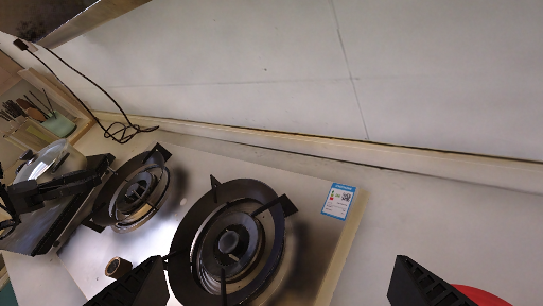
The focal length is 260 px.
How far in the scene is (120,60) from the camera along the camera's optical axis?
706 millimetres

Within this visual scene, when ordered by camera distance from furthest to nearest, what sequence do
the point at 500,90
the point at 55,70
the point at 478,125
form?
the point at 55,70, the point at 478,125, the point at 500,90

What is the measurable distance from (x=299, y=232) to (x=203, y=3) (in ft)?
1.33

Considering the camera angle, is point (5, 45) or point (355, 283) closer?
point (355, 283)

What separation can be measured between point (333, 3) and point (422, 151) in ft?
0.86

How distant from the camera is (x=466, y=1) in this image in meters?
0.24

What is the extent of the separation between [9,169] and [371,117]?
1.79 metres

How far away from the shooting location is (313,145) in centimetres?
53.6

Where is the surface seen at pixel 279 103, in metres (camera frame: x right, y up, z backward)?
(0.016, 0.097, -0.511)

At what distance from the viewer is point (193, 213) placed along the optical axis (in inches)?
21.45

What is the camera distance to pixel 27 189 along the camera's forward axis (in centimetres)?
61.9

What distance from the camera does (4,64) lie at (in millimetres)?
1288

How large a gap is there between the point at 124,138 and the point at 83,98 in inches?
16.50

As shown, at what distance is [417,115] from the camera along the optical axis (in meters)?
0.37

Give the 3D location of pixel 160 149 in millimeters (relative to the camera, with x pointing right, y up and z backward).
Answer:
(-322, 11, -752)

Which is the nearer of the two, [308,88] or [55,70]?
[308,88]

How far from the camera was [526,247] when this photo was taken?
328 millimetres
